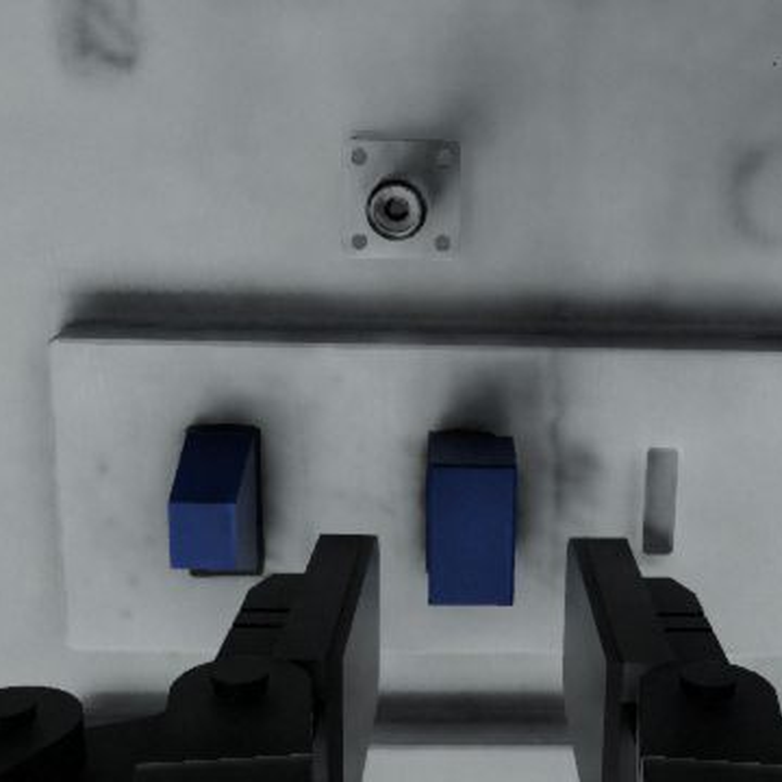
Query: Please estimate the fingertips' distance from the blue block at 222,528.
Result: 45mm.
Query: After going 28mm forward, am I still short of the spot at pixel 537,153? Write 1 for yes and 0 for no.
Result: 1
Query: In the tool frame, where vertically is the spot at pixel 524,157 compared with the gripper's line of pointing?
Result: Up: 52mm.
Query: In the camera on the hand, the spot at pixel 537,153 is how much up or down from the gripper center line?
Result: Up: 52mm.
Query: Estimate how far the spot at pixel 537,153 sits to the left or right of the gripper tips.
Result: Right: 10mm.
Query: Give the along-axis distance from the fingertip plane to the spot at pixel 524,157.
Result: 54mm.
